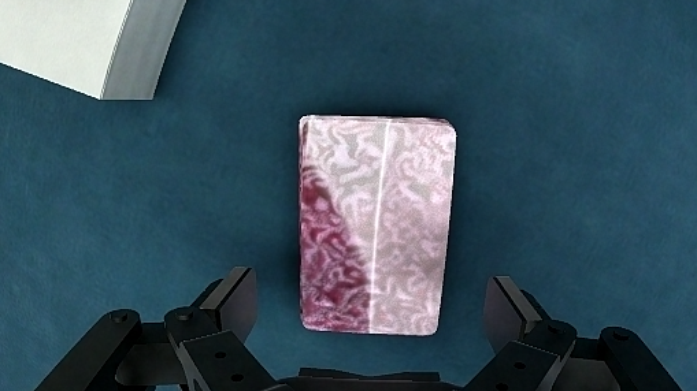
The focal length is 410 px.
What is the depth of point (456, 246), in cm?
16.8
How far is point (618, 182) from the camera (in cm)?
16.1
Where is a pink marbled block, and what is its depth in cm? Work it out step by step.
Pixel: (384, 270)
Edges: (299, 223), (448, 226)
Span in the image = √((448 − 299)² + (226 − 223)²) = 149 px
Actual span ≈ 5.8 cm
Distance from the camera = focal length × actual span ÷ span in the image = 410 × 5.8 ÷ 149 = 16.0 cm
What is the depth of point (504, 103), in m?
0.154
